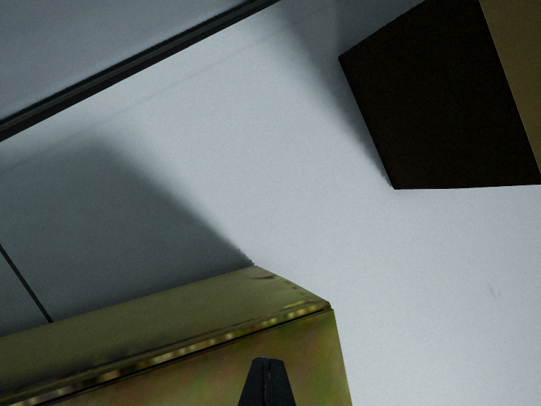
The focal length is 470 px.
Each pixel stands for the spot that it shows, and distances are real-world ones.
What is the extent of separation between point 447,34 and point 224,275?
0.610ft

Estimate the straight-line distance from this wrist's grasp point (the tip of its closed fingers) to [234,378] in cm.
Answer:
8.5

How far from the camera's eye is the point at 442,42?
0.784 feet

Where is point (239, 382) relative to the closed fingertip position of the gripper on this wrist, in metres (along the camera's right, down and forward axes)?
(-0.011, 0.031, 0.079)

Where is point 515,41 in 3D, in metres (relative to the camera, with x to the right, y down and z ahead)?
(0.100, -0.066, 0.195)

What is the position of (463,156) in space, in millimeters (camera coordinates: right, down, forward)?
(107, -26, 263)

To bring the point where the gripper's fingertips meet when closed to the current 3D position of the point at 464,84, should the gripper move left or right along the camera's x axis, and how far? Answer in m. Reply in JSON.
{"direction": "right", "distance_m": 0.099}

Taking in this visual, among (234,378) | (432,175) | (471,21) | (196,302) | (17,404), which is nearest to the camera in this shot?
(17,404)

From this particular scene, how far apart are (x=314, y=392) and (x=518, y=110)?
151 mm

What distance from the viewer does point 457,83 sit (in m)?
0.243

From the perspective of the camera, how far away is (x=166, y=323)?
222mm

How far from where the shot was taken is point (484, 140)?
24.4 centimetres

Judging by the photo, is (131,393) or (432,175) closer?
(131,393)

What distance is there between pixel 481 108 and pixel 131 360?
20.0 centimetres

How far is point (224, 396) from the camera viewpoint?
19.0 centimetres

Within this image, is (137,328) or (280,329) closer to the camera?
(280,329)

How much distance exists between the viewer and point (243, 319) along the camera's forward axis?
0.675ft

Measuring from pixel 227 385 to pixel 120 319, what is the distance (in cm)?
8.4

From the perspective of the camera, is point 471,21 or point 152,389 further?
point 471,21

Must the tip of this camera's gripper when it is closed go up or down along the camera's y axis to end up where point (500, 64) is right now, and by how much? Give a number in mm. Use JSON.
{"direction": "up", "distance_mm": 104}

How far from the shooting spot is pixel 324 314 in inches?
8.02

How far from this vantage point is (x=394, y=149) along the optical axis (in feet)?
1.052

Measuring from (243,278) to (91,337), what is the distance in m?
0.090

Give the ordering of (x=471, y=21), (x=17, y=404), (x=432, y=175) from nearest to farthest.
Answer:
1. (x=17, y=404)
2. (x=471, y=21)
3. (x=432, y=175)

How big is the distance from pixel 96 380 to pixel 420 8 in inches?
8.93

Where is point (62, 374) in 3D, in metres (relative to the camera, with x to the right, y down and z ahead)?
(-0.082, 0.067, 0.186)

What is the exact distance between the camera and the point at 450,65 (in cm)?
24.2
